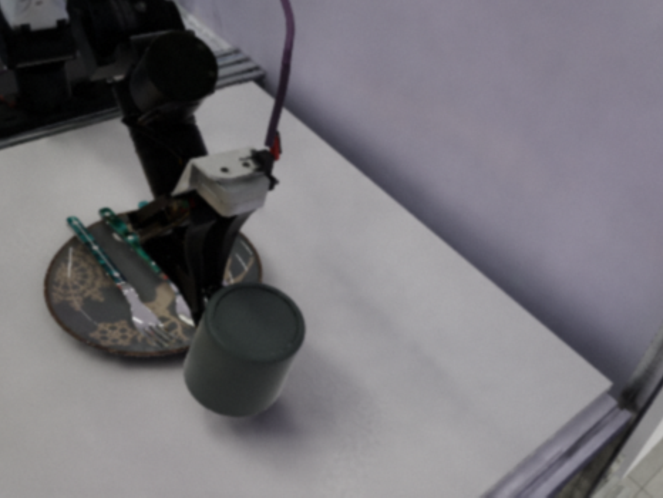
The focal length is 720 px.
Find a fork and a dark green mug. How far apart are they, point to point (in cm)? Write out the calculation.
Fork: pixel (73, 222), depth ≈ 78.1 cm
Dark green mug: pixel (261, 350), depth ≈ 59.1 cm
Gap in the image plane ≈ 27.1 cm
Depth gap = 78.1 - 59.1 = 19.0 cm
Straight-line distance = √(gap in the image plane² + depth gap²) = √(27.1² + 19.0²) = 33.1 cm
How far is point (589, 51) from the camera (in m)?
0.692
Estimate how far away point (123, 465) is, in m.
0.617
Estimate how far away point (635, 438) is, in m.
0.984
